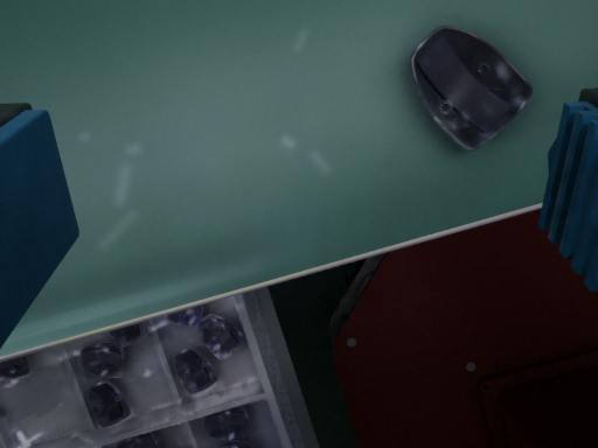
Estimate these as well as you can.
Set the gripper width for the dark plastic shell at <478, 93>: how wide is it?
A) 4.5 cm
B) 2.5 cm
A
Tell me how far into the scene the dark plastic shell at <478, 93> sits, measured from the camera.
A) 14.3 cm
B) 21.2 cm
B
